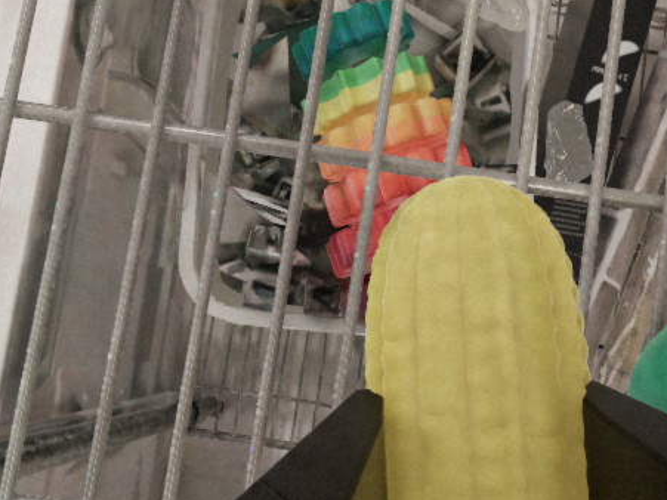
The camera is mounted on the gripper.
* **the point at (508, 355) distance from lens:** 9.3cm.
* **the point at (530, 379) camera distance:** 9.3cm.
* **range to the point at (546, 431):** 9.2cm.
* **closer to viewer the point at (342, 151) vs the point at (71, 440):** The point at (342, 151).
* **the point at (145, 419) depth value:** 59.6cm.
